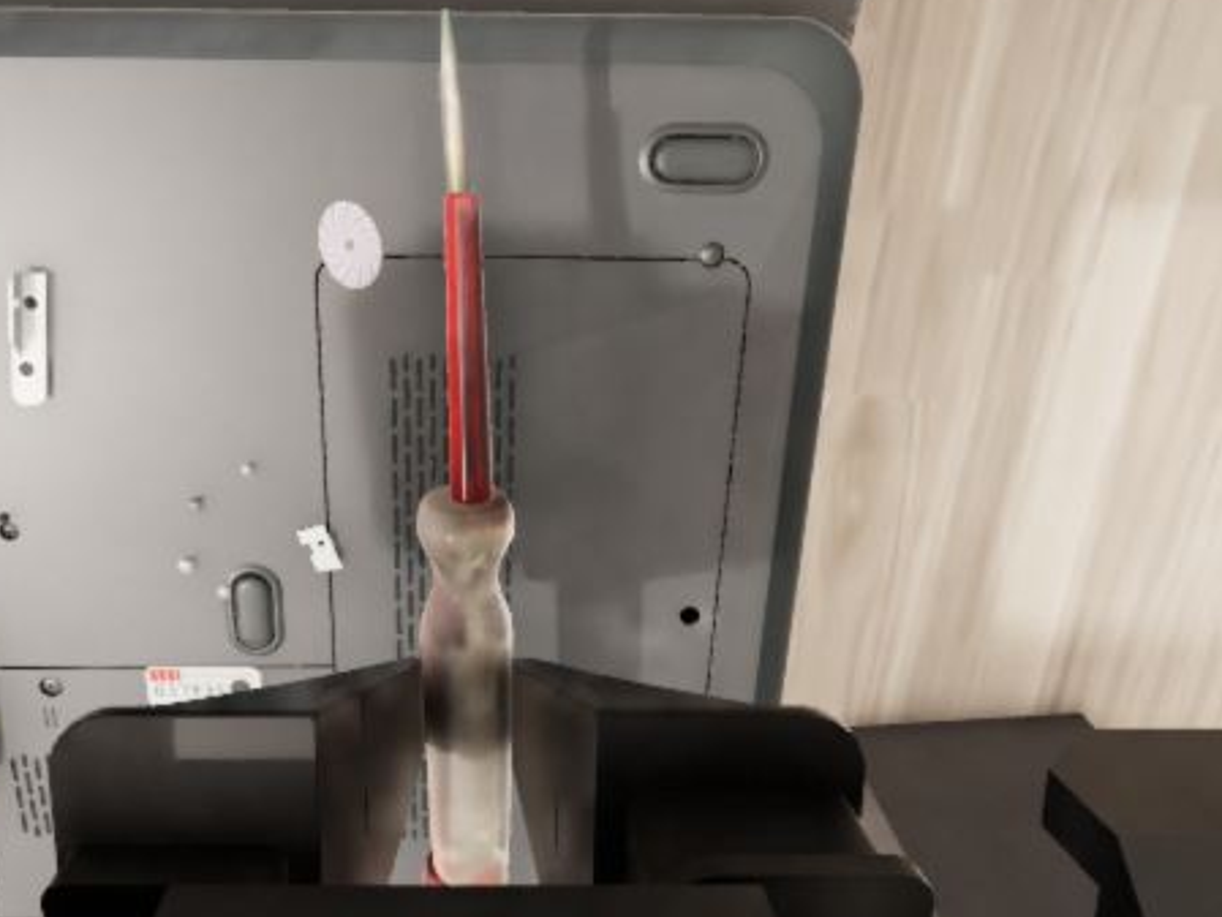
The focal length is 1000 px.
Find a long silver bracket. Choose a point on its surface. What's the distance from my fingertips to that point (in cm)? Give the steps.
Where the fingertips would meet: pixel (475, 678), depth ≈ 18.0 cm
Long silver bracket: pixel (34, 346), depth ≈ 18.9 cm
Ahead = object depth - fingertip depth = 18.9 - 18.0 = 0.9 cm
Right of the fingertips ≈ -8.4 cm
Down from the fingertips ≈ -6.0 cm
Distance = √(ahead² + right² + down²) = √(0.9² + (-8.4)² + (-6.0)²) = 10.4 cm
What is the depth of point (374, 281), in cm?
18.7
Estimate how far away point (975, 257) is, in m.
0.496
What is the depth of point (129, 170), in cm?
17.9
